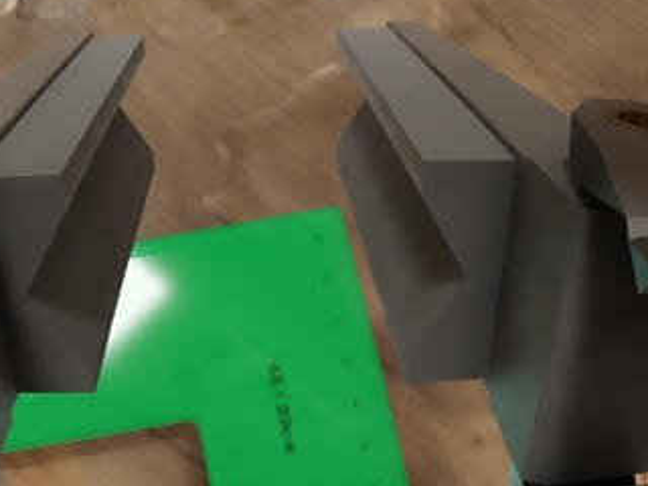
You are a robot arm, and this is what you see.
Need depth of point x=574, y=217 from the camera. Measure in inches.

1.9in

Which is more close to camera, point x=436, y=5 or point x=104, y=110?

point x=104, y=110

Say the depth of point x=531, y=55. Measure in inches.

8.1in

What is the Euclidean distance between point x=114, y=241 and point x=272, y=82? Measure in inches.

4.9in

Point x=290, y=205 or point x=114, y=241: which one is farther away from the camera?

point x=290, y=205

